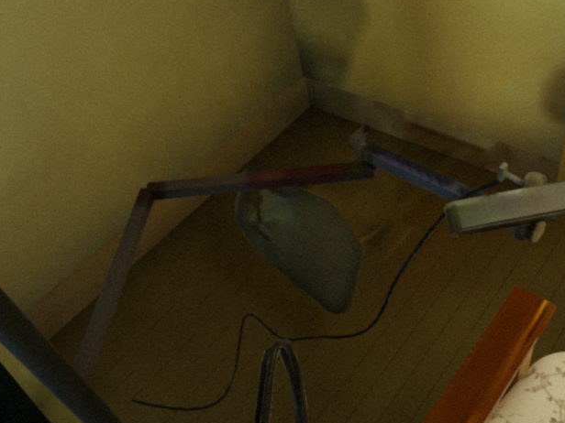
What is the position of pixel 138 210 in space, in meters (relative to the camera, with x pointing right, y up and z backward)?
(-0.225, 0.002, -0.932)

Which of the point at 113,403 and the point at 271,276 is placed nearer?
the point at 113,403

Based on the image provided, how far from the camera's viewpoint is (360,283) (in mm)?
2156

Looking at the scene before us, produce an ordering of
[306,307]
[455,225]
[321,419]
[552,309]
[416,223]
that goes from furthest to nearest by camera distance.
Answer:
1. [416,223]
2. [306,307]
3. [321,419]
4. [552,309]
5. [455,225]

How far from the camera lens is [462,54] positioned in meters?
2.135

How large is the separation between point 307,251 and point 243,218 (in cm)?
24.6

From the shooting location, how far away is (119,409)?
1.994 metres

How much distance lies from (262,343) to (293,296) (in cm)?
21.7

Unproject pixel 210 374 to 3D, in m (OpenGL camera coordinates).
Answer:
(-0.244, -0.553, -2.020)

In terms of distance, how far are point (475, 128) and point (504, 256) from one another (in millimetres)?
542

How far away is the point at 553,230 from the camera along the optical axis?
7.063ft

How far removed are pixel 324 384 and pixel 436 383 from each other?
356 mm

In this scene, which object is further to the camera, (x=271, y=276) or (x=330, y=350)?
(x=271, y=276)

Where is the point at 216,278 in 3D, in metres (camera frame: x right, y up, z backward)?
(-0.253, -0.261, -2.301)

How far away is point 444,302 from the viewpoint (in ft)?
6.669

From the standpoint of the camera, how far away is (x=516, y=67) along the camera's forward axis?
201.8 centimetres

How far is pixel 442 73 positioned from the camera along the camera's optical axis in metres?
2.257

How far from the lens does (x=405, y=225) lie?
7.556ft

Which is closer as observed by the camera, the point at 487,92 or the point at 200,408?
the point at 200,408

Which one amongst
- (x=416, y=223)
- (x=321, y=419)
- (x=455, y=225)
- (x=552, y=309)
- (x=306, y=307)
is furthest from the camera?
(x=416, y=223)

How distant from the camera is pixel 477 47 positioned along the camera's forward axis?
207.2 centimetres

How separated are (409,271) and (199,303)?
79.2cm

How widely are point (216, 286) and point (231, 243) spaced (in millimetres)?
215
